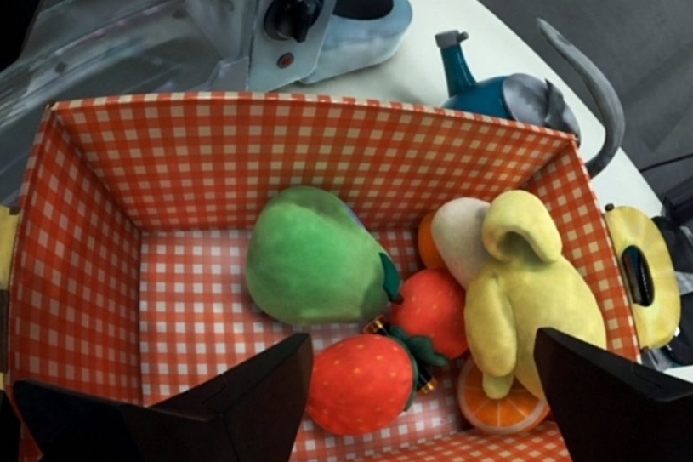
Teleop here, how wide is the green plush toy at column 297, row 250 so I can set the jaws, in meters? Approx. 0.063 meters
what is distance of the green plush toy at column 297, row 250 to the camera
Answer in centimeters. Approx. 15.7 centimeters
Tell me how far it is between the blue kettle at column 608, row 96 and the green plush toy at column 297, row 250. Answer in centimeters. Approx. 19.7 centimeters
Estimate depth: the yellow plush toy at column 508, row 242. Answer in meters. Approx. 0.162 meters
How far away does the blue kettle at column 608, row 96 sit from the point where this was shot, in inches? Approx. 7.6 inches
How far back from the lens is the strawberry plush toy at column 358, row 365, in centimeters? Approx. 15.9 centimeters
